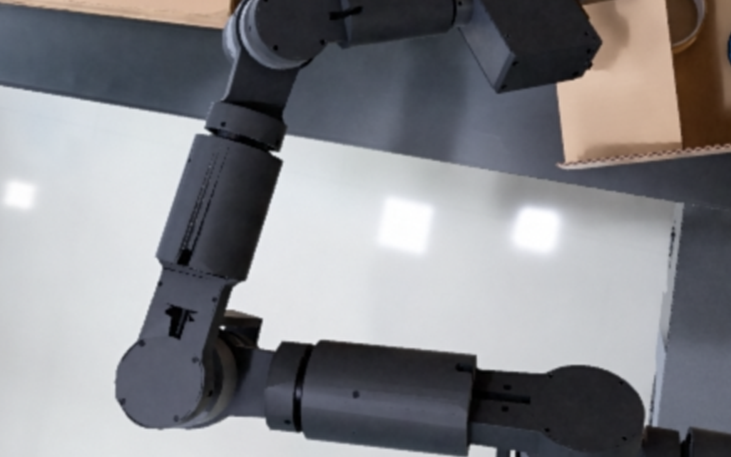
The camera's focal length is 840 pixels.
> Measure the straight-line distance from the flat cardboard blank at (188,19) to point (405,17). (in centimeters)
55.0
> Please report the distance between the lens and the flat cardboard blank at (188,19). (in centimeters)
108.3
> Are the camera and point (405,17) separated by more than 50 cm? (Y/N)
Y
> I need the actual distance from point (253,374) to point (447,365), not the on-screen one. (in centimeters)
14.9
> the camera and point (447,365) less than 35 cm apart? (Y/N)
N
